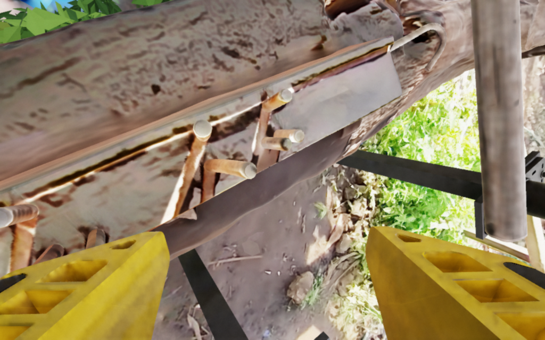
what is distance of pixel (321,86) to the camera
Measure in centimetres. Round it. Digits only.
24
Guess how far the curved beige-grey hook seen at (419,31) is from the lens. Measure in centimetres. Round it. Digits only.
34
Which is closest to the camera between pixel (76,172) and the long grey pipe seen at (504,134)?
pixel (76,172)
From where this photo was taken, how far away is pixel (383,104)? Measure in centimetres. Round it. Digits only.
27
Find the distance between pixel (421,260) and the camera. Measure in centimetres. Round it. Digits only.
7
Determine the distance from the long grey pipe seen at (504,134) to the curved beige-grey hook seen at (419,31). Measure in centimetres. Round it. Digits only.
19
